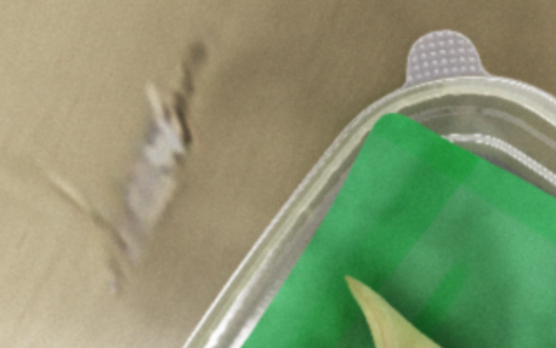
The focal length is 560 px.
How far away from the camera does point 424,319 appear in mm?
140

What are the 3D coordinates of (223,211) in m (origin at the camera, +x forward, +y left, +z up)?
(0.151, 0.012, -0.009)

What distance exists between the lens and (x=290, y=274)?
142 mm

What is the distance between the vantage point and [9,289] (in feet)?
0.547

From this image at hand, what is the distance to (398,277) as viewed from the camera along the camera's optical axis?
140 mm

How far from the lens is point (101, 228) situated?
0.522 ft

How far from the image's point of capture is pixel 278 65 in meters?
0.143

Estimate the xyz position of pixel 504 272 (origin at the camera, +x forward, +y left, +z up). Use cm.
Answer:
(13.4, -5.8, -2.5)

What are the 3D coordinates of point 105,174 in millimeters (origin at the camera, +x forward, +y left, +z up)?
(157, 42, 0)

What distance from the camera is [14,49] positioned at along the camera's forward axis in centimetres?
15.7

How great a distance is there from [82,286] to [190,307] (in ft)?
0.094

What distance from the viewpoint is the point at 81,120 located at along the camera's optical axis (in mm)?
156

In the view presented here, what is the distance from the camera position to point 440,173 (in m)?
0.134
